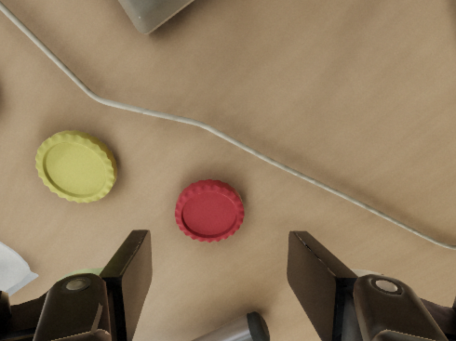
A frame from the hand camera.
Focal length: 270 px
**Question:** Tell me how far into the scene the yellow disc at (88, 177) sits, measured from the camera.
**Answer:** Around 11.3 cm

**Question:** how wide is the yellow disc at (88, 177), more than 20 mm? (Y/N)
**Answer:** Y

